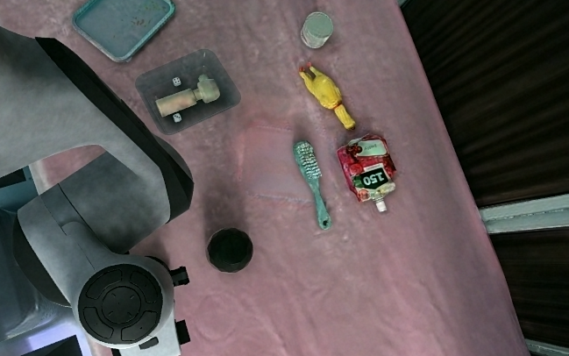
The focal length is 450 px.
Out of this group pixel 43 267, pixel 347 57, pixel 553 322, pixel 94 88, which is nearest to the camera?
pixel 94 88

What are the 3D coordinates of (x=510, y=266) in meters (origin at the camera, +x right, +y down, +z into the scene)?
(0.503, 0.196, 1.002)

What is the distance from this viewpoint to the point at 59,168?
72.6 cm

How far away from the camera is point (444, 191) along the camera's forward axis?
883 millimetres

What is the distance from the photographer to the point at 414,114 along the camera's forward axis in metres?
0.90

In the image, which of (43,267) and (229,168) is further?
(229,168)

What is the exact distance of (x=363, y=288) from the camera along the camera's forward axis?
2.650 ft

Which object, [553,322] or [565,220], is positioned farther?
[553,322]

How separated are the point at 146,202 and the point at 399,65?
0.65 metres

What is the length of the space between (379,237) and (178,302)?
0.37 m

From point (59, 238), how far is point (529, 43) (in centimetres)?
76.4

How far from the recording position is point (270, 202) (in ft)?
2.62

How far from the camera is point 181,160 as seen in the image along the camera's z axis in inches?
18.49

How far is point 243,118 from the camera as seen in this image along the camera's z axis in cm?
81.4

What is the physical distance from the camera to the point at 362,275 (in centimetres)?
81.1

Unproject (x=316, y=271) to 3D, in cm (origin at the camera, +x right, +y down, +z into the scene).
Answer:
(5.7, 16.4, 79.3)

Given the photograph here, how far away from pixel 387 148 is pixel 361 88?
0.423 ft
